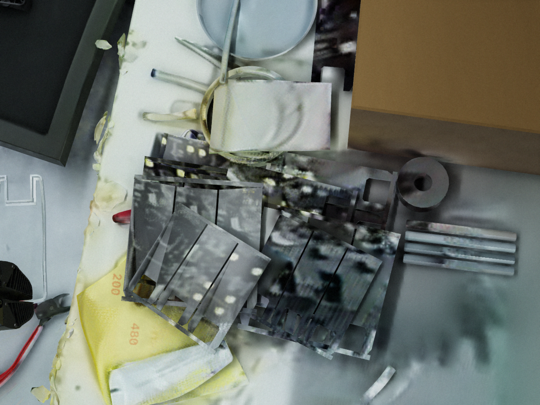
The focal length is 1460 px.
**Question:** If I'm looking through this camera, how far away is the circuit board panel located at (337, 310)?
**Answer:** 122 centimeters

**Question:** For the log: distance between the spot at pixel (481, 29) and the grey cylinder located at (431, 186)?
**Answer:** 16 centimeters

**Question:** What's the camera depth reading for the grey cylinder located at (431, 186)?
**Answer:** 125 centimeters

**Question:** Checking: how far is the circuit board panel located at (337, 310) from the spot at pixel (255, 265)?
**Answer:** 8 centimeters

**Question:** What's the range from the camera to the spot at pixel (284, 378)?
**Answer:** 125 centimeters

